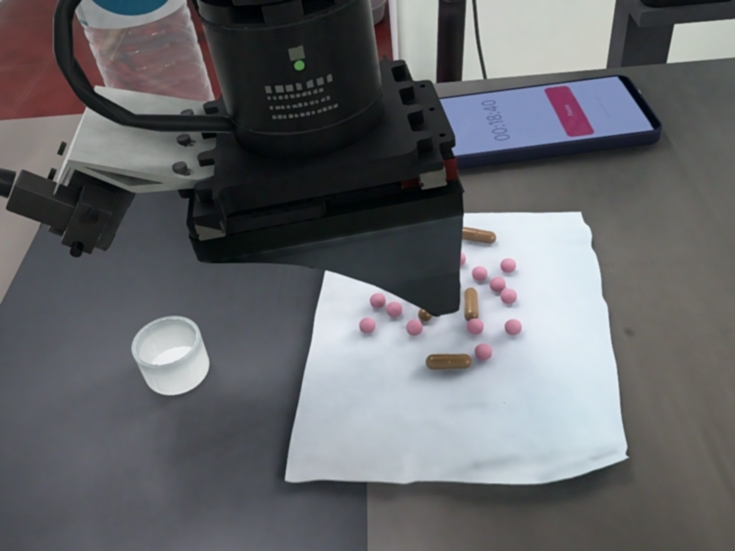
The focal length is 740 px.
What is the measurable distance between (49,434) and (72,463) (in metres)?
0.022

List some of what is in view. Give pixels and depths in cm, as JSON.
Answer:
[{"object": "capsule", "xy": [441, 364], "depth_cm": 33.3}, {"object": "phone", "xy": [585, 128], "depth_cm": 45.9}]

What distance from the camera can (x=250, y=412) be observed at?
0.332m

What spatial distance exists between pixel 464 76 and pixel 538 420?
1351 millimetres

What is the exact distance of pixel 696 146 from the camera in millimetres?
453

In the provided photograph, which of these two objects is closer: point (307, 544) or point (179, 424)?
point (307, 544)

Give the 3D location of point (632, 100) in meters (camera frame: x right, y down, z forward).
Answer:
(0.172, -0.114, 0.479)

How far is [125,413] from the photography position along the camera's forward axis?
13.31 inches

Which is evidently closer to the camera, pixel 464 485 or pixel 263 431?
pixel 464 485

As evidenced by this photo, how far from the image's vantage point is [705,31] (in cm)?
153.1

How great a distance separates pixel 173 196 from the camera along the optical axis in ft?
1.517

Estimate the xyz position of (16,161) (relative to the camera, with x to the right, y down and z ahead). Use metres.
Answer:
(-0.243, -0.079, 0.511)

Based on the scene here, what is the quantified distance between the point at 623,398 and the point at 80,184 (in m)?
0.238

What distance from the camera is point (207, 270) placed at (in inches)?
16.02

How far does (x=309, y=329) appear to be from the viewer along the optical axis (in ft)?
1.204

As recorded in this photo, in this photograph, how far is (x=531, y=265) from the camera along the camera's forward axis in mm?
384

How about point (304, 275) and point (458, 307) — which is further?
point (304, 275)

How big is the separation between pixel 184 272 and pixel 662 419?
9.94 inches
